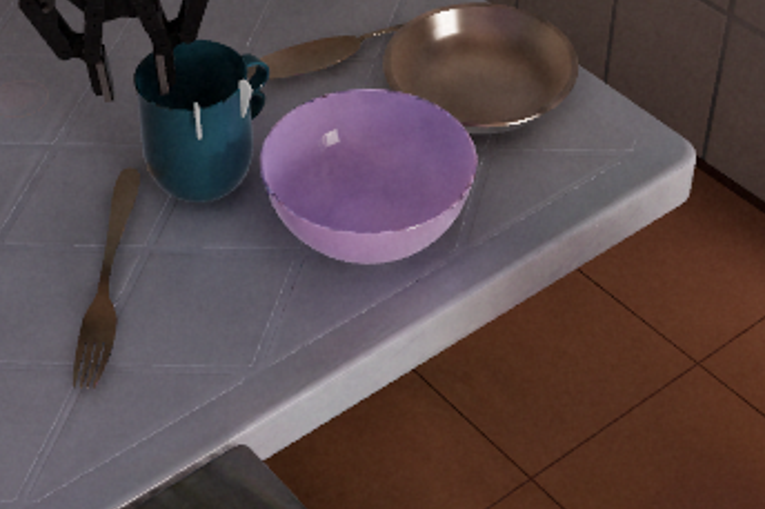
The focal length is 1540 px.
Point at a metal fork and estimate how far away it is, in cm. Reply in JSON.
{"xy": [130, 183], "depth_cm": 115.6}
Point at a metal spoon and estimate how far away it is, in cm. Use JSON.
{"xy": [339, 52], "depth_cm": 126.5}
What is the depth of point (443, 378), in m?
1.994
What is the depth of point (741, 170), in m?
2.226
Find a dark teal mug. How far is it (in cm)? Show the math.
Pixel: (207, 87)
Endpoints: (201, 40), (201, 202)
Size in the image = 202 - 40 = 162 px
Actual size ≈ 11.9 cm
Depth = focal length * actual size / size in the image = 1540 * 11.9 / 162 = 113.1 cm
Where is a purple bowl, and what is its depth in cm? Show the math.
Pixel: (401, 154)
Endpoints: (262, 176), (475, 176)
Size in the image = 475 - 262 = 213 px
Actual size ≈ 15.1 cm
Depth = focal length * actual size / size in the image = 1540 * 15.1 / 213 = 109.2 cm
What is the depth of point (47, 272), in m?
1.092
